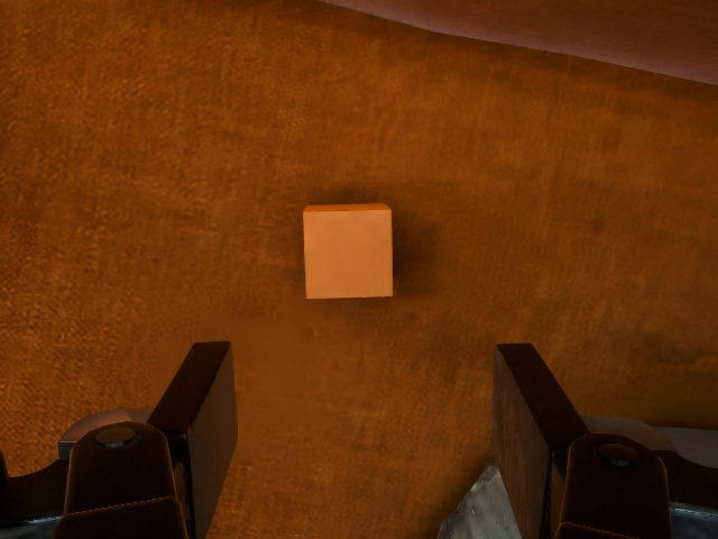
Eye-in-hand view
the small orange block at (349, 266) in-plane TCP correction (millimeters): 4 left and 5 up
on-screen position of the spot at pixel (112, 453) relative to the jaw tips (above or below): below
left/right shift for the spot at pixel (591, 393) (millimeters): 77 right
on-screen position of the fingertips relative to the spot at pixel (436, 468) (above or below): above
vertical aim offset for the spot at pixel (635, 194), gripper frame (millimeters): 21 up
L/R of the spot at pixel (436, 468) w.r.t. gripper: right
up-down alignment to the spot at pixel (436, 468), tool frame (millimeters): 72 down
